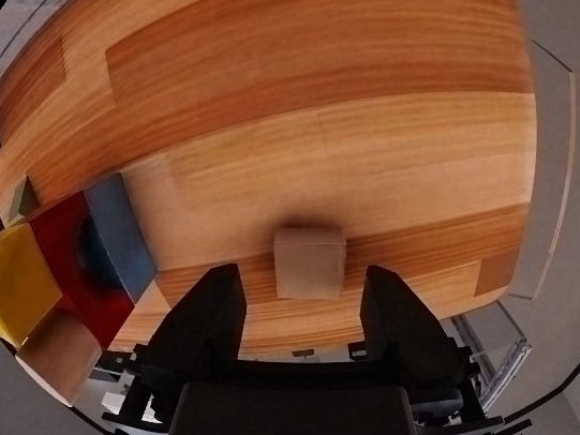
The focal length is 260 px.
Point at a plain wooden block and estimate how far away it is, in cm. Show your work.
Pixel: (317, 265)
Edges: (274, 263), (345, 263)
Apparent size = 345 - 274 = 71 px
Physical size: about 2.9 cm
Depth = focal length * physical size / apparent size = 260 * 2.9 / 71 = 10.6 cm
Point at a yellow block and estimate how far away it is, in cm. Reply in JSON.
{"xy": [24, 274], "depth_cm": 4.5}
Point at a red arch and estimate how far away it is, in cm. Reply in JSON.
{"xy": [50, 219], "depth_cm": 5.8}
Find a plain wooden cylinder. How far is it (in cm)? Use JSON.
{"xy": [49, 354], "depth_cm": 4.9}
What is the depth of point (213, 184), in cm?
10.7
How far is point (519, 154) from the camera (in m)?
0.098
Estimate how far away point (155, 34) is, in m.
0.075
